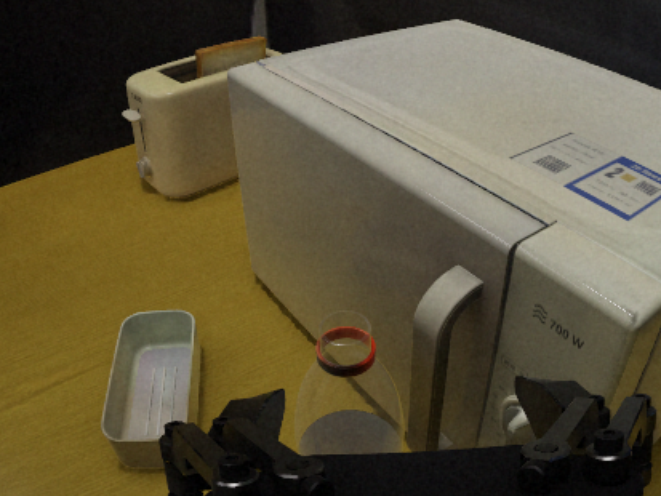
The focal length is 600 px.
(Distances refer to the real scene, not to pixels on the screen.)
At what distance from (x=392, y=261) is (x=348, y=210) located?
54 mm

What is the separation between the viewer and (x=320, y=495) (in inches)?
4.37

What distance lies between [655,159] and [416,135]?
168 mm

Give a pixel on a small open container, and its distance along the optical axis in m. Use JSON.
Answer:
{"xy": [138, 372], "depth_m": 0.570}

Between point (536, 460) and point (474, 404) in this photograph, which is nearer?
point (536, 460)

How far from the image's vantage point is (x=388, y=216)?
387 millimetres

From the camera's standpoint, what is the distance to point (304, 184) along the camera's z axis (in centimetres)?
47.6

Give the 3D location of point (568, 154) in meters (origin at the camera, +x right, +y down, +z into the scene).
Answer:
(0.158, -0.062, 0.373)

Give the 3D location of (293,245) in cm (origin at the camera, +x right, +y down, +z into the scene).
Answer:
(-3.3, -0.2, 54.1)

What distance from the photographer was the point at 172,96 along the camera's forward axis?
29.33 inches

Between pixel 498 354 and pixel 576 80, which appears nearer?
pixel 498 354

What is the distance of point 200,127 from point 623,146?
56.8 centimetres

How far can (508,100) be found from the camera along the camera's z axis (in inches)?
17.75

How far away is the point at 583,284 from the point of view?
0.27 meters

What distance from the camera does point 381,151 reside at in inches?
15.30

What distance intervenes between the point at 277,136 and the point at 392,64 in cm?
12.9

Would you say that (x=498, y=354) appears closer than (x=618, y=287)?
No

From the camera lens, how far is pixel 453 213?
0.33 meters
